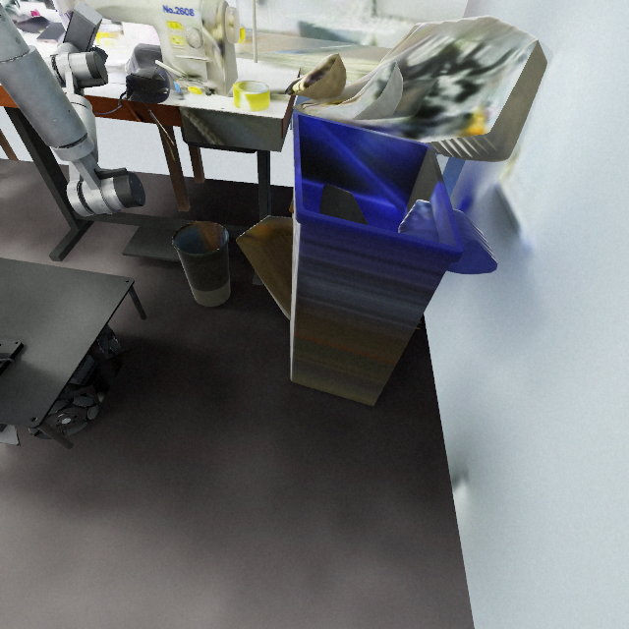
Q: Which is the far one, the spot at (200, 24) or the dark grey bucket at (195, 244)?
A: Farther: the dark grey bucket at (195, 244)
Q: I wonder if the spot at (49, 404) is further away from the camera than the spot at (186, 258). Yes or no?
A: no
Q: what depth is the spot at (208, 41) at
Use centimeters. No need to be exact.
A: Somewhere near 100 centimeters.
